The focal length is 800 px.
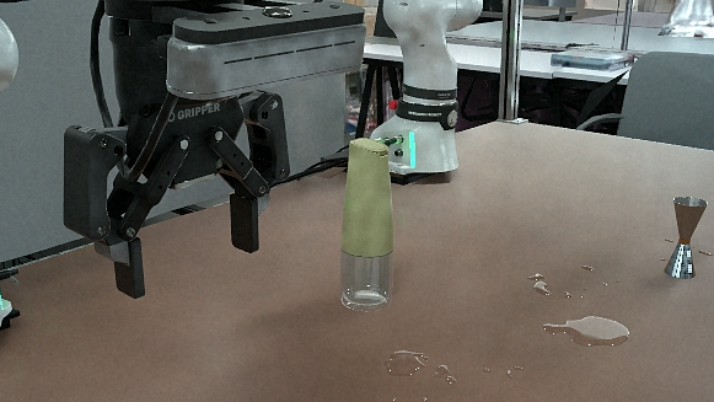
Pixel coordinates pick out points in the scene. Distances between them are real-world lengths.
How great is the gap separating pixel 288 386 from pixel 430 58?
0.890 m

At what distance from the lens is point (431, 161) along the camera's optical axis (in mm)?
1670

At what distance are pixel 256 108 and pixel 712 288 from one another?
0.935 m

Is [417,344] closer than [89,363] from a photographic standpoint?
No

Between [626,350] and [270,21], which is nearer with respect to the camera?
[270,21]

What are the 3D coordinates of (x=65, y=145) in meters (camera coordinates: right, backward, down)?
(-0.157, -0.421, -0.030)

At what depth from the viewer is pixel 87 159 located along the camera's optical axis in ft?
1.339

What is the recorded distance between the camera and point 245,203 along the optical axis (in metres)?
0.515

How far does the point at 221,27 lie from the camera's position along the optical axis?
35.7 cm

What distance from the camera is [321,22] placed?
15.69 inches

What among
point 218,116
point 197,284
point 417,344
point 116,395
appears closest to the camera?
point 218,116

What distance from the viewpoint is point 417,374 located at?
0.940 metres

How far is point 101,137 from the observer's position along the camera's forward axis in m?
0.410

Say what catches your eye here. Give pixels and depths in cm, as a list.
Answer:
- silver metal jigger (685, 219): 121.2 cm
- green bottle (366, 256): 106.8 cm

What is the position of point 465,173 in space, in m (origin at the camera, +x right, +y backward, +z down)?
(0.237, -1.765, -0.059)

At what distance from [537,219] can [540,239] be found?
105 mm

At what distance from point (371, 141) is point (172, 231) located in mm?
482

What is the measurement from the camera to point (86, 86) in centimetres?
196.2
